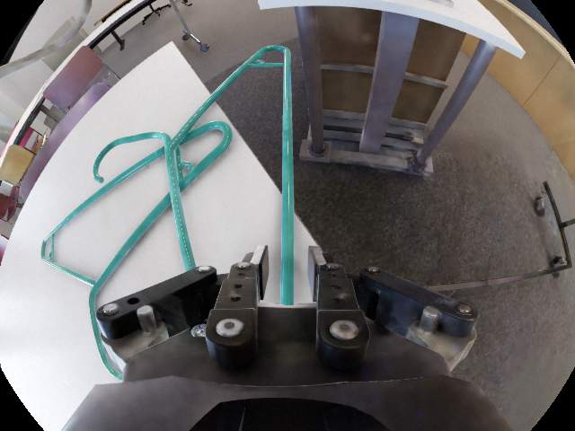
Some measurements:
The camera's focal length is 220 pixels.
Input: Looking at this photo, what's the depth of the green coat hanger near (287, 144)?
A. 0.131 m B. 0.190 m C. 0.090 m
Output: B
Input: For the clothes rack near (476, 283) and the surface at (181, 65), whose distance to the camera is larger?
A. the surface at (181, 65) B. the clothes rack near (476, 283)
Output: B
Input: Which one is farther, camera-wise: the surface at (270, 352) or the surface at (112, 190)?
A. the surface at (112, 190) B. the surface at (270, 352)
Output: A
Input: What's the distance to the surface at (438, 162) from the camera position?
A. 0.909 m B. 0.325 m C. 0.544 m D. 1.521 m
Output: A
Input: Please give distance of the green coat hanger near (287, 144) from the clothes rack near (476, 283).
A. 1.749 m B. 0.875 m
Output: B
